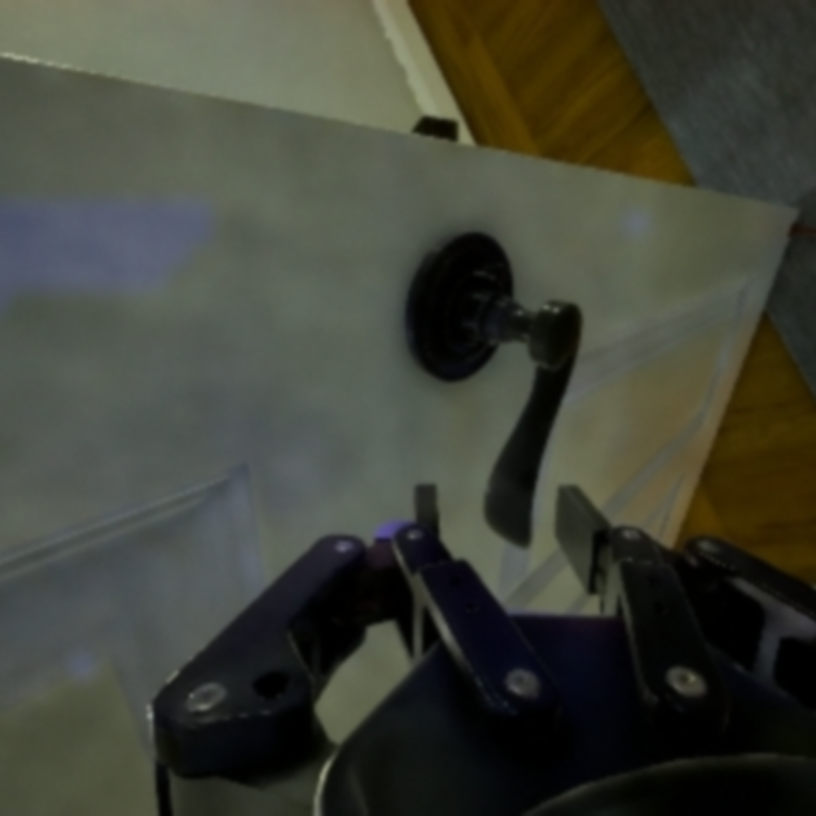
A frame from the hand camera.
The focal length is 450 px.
Advance the TCP 2 inches along its approach direction: would it remain short of the point at 358,502? Answer yes or no. no
Am I, at my fingertips, closer than 5 inches to the point at 647,202? Answer yes or no. no
Is the point at 638,262 still farther away than 10 inches along the line the tool tip is pointing? Answer yes or no. no
Quick one: lateral offset from the jaws to the point at 638,262? right by 5.2 inches
